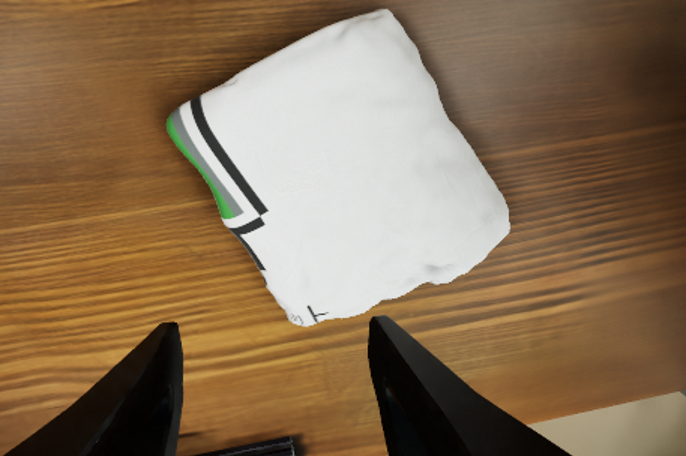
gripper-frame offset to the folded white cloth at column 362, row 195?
Right by 0.048 m / down by 0.034 m / forward by 0.143 m
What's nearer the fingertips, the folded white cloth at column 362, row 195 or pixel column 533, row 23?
The folded white cloth at column 362, row 195
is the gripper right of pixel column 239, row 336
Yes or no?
Yes
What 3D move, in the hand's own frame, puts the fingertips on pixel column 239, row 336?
Left by 0.034 m / down by 0.163 m / forward by 0.166 m
